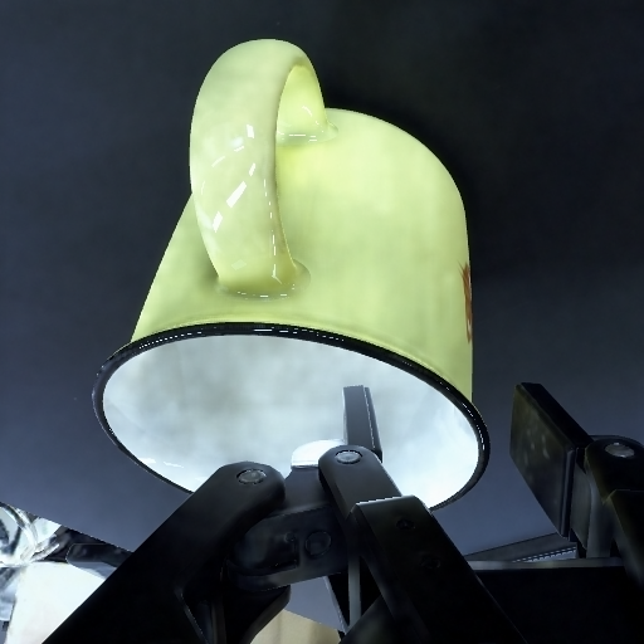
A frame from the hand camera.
Could you figure out which of pixel (258, 350) and pixel (326, 321) is farther away?
Answer:
pixel (258, 350)
Could you figure out which of pixel (117, 181) and pixel (528, 447) is farther away?
Answer:
pixel (117, 181)
Could you figure out which of pixel (8, 184) and pixel (243, 181) is farther away?
Answer:
pixel (8, 184)
What's the depth to pixel (5, 440)?
Answer:
0.388 metres
